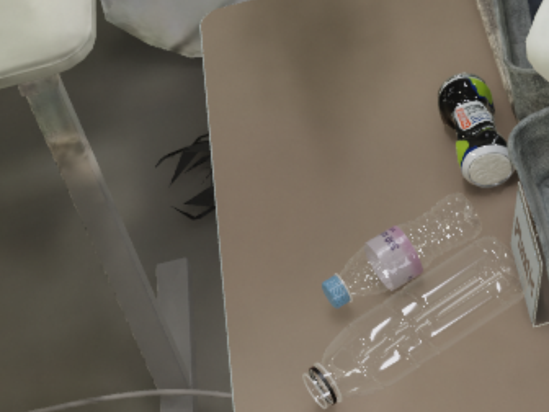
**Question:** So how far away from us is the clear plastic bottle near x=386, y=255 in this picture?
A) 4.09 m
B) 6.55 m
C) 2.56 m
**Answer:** C)

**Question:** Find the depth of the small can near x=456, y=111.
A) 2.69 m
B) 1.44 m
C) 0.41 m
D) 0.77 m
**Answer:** A)

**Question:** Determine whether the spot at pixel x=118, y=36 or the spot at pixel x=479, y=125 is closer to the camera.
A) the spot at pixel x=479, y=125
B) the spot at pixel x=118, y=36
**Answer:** A)

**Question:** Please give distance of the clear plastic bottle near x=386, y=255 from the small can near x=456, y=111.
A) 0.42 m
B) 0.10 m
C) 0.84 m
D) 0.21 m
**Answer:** D)

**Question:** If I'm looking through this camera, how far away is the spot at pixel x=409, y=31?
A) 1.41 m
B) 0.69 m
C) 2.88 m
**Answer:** C)

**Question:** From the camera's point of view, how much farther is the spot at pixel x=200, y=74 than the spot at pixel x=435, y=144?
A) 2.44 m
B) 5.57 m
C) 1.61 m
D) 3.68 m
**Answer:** C)

